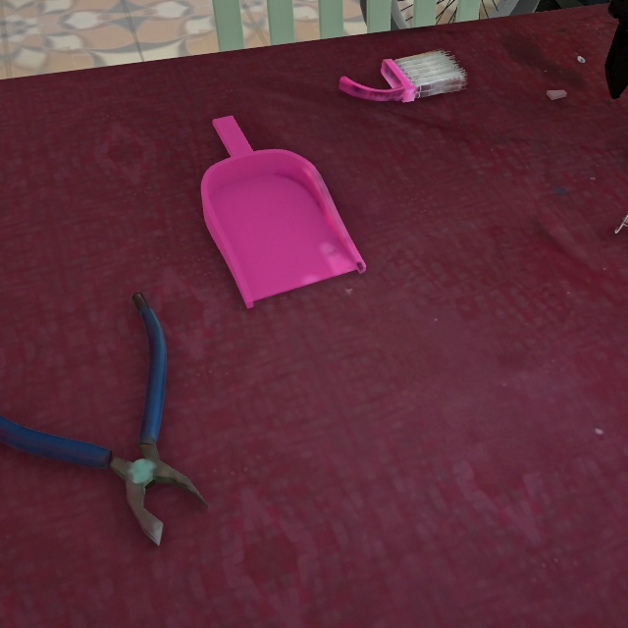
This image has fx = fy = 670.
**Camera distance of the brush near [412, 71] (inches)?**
22.0

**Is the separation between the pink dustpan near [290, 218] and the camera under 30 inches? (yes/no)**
Yes

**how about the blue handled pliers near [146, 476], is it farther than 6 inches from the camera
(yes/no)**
Yes

